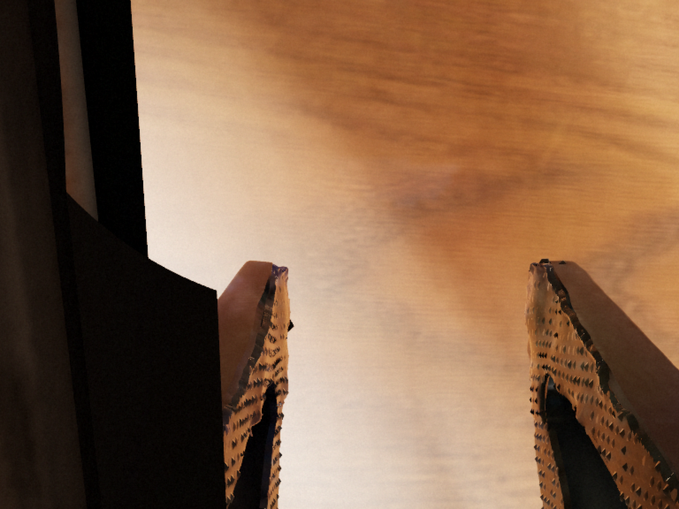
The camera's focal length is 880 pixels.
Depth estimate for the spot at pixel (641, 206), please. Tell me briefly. It's about 270 mm away.
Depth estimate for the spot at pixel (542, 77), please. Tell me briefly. It's about 250 mm away.
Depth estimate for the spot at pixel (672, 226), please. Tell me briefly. It's about 275 mm away.
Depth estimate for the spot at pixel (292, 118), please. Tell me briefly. It's about 238 mm away.
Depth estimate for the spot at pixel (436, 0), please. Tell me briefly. It's about 236 mm away.
